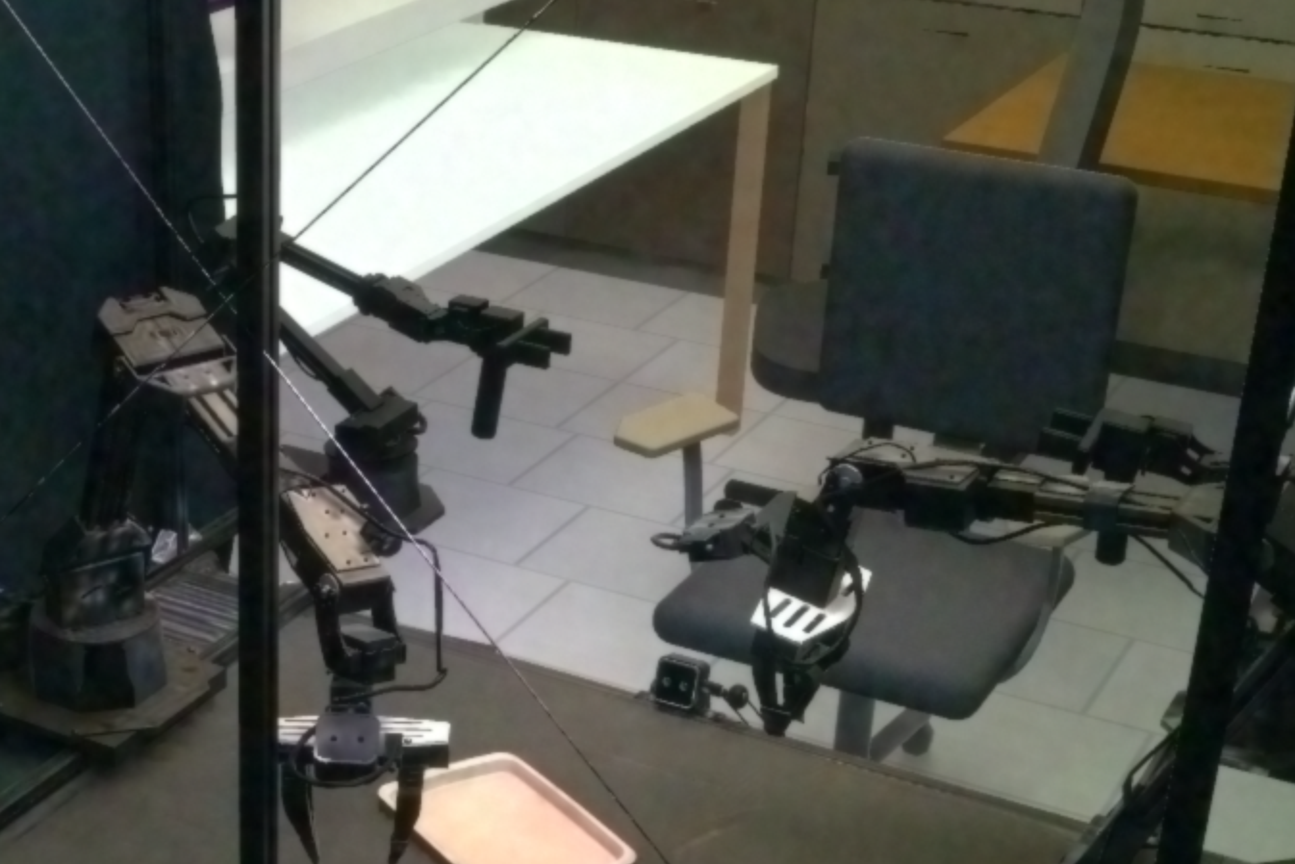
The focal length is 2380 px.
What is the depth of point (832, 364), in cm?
353.2
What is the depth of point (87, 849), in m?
2.092
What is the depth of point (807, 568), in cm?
181.2
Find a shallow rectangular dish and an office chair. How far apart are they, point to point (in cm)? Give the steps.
Shallow rectangular dish: at (570, 849), depth ≈ 208.9 cm
Office chair: at (961, 297), depth ≈ 338.6 cm
Gap in the image plane ≈ 95.2 cm
Depth gap = 338.6 − 208.9 = 129.7 cm
Total distance = √(gap in the image plane² + depth gap²) = √(95.2² + 129.7²) = 160.9 cm
